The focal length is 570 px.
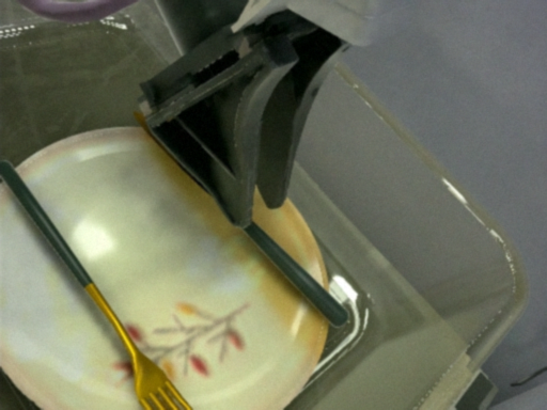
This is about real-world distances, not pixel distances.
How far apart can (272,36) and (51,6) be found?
96 millimetres

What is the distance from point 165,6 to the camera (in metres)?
0.28

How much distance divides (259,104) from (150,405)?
0.517 ft

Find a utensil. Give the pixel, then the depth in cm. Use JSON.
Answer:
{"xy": [316, 290], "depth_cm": 34.7}

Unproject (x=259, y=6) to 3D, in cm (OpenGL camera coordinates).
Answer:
(-0.6, 8.2, -23.4)

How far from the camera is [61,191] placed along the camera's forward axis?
0.34m

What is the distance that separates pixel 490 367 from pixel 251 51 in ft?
1.07

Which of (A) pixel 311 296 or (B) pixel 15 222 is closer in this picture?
(B) pixel 15 222

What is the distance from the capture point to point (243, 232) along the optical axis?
0.38 m

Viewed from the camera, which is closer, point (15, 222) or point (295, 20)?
point (295, 20)

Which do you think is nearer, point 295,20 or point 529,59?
point 295,20

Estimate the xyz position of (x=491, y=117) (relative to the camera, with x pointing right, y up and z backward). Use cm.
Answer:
(14.0, 5.6, -36.5)

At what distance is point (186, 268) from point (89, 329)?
0.07 metres

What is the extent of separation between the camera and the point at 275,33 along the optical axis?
0.26 m

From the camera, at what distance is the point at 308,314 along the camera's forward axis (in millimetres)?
351

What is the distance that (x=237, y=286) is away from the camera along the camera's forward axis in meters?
0.35

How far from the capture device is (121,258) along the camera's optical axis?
1.080 ft

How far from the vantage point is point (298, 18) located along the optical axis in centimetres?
26.4

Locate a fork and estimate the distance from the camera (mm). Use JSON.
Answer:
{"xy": [153, 384], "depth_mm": 288}
